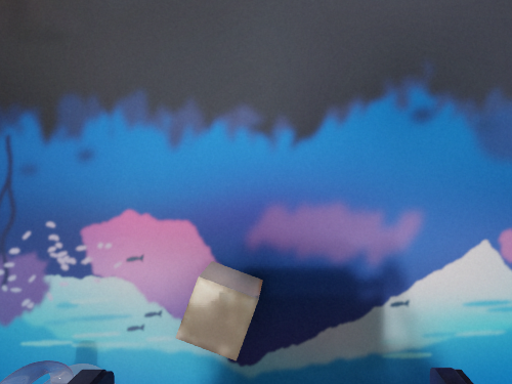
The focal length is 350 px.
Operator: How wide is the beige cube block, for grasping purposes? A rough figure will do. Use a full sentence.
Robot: Measured across, the beige cube block comes to 5 cm.
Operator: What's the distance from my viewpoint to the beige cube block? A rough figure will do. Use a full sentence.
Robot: The distance from the camera to the beige cube block is 27 cm.
